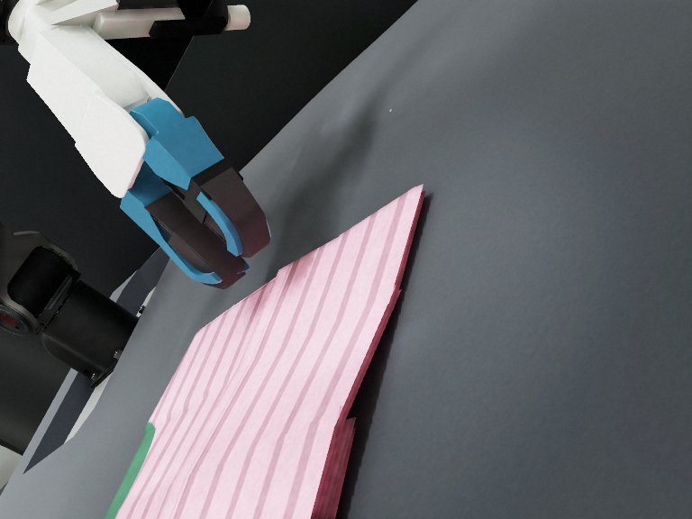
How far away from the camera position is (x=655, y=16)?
34.9 cm

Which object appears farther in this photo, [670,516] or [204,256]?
[204,256]

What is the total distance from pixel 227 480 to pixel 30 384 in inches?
42.74

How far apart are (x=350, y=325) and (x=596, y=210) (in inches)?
5.48

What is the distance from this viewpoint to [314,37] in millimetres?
755

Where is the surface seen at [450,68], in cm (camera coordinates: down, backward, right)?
(-12.8, -52.4, 7.1)

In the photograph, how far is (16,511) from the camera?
0.780 m

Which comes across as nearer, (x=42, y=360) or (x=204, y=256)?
(x=204, y=256)

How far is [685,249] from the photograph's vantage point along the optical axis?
0.815ft

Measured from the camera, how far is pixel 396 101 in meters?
0.579

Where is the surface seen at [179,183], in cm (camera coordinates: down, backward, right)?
(-4.6, -46.8, -10.0)

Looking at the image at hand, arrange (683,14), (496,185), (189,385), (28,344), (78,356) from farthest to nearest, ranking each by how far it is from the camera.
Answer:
(28,344) → (78,356) → (189,385) → (496,185) → (683,14)

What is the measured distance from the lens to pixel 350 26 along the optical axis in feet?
2.413

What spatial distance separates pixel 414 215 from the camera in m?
0.420

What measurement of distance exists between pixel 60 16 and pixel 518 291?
0.346 m

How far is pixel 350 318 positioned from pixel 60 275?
1.913ft

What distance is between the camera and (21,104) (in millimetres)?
889
